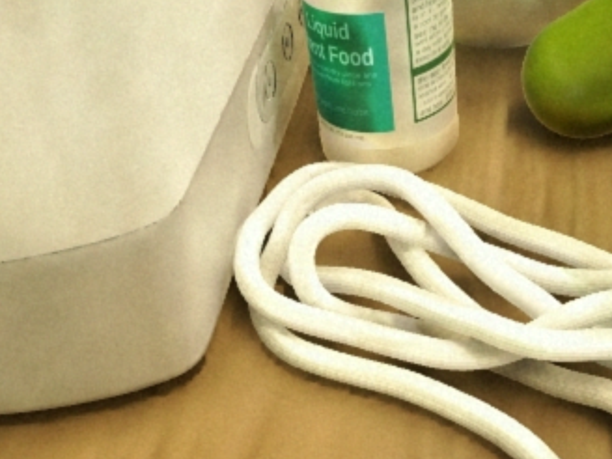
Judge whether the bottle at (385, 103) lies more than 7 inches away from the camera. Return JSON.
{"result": true}
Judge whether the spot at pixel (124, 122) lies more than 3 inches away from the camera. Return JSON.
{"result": true}
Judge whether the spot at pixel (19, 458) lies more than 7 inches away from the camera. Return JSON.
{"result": true}
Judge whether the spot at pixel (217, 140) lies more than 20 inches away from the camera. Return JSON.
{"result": false}
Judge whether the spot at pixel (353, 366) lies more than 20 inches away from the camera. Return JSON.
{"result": false}
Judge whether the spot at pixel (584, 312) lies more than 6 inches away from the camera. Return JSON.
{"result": true}
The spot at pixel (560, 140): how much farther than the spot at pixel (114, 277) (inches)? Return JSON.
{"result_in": 3.4}
